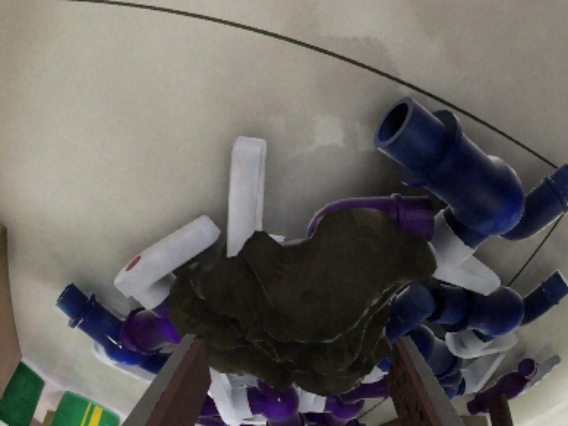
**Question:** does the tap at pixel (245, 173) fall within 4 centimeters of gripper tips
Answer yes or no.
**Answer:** No

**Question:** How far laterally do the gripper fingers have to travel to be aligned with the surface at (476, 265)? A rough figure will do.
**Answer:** Right: 8 centimeters

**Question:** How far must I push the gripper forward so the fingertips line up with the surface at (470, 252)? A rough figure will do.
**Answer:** About 2 centimeters

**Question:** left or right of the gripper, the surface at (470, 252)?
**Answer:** Right

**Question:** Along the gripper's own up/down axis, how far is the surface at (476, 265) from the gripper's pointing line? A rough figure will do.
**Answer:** Up: 2 centimeters

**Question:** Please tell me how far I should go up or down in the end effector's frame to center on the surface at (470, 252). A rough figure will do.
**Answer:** Up: 3 centimeters

